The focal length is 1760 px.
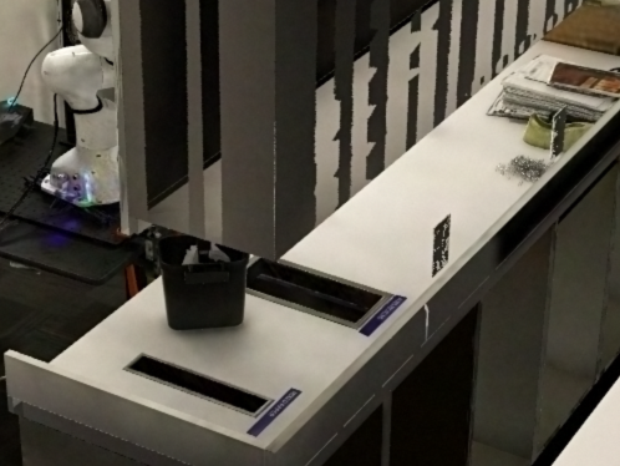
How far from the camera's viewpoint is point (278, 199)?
2922 mm

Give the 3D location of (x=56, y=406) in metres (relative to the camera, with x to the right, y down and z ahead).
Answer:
(-0.492, 0.337, 3.425)

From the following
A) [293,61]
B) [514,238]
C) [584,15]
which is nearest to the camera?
[293,61]

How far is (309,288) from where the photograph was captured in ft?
12.883

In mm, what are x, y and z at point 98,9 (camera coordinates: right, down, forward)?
(-451, -478, 3766)

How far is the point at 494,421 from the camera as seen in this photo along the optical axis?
4.545 meters

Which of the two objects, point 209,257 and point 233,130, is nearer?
point 233,130

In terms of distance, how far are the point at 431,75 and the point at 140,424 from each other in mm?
944

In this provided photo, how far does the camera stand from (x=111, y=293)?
5.440 m

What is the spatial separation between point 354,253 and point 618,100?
95.6cm

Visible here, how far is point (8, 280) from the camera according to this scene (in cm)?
549.7

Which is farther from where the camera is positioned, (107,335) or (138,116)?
(107,335)

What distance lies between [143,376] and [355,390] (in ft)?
1.451

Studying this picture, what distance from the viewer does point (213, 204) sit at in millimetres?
3144

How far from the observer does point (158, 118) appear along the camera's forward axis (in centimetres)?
310.6

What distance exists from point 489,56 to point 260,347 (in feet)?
2.551

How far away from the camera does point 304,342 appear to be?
3667mm
